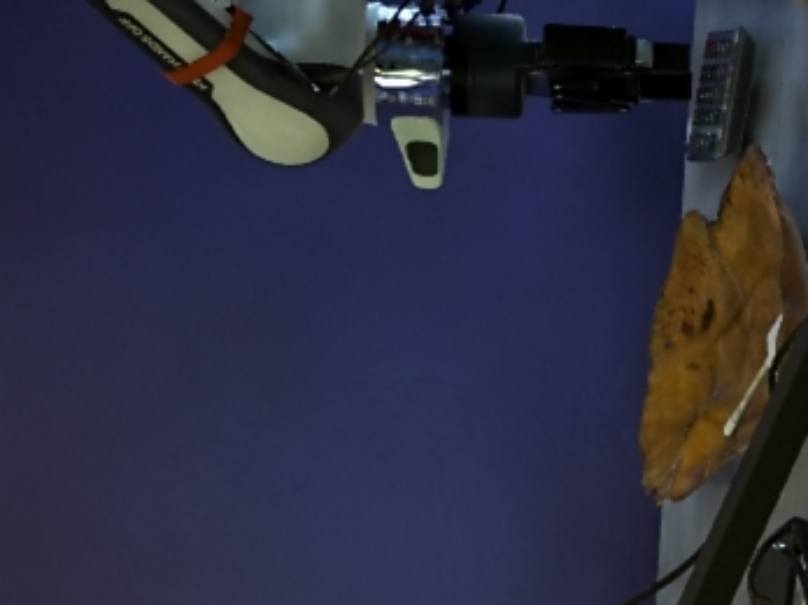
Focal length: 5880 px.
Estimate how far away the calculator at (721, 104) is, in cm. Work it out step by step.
Real size ~ 10.0 cm
Opposite edges: (711, 162), (734, 30)
Apparent size = sqrt((734 - 711)**2 + (162 - 30)**2) = 134 px
Depth = focal length * real size / apparent size = 5880 * 10.0 / 134 = 438.8 cm
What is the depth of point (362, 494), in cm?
438.8
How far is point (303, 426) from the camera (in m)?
4.39
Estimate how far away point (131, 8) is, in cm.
398.4
